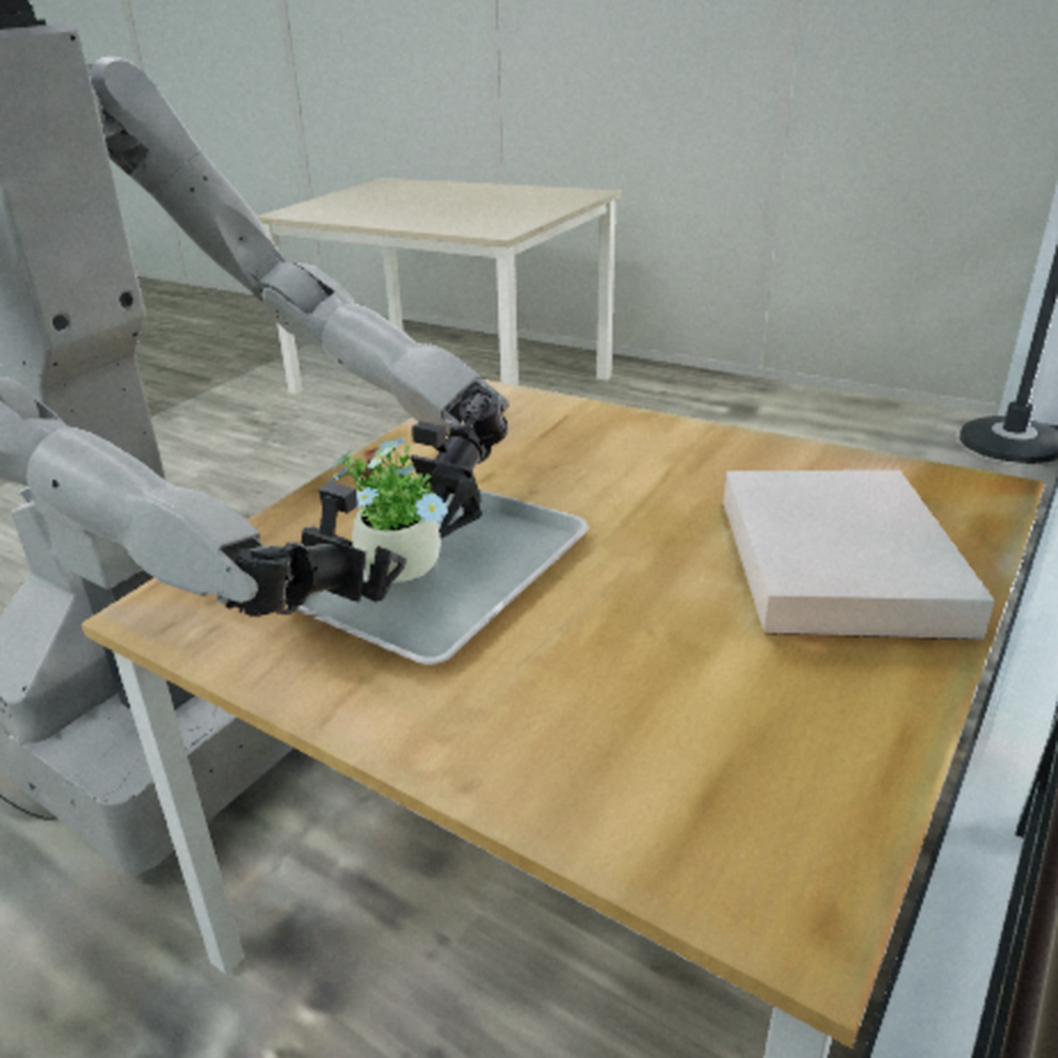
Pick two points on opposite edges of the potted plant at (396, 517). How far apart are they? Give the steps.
Physical size ≈ 18.0 cm
Endpoints: (371, 450), (418, 575)
Size in the image = sqrt((418 - 371)^2 + (575 - 450)^2) = 134 px
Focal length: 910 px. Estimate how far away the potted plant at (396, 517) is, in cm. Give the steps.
Depth = focal length * physical size / size in the image = 910 * 18.0 / 134 = 122.2 cm
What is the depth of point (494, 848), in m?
0.882
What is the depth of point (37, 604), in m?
1.863
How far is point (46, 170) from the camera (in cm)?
128.6
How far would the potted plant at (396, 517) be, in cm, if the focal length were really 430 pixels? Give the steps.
Depth = focal length * physical size / size in the image = 430 * 18.0 / 134 = 57.8 cm
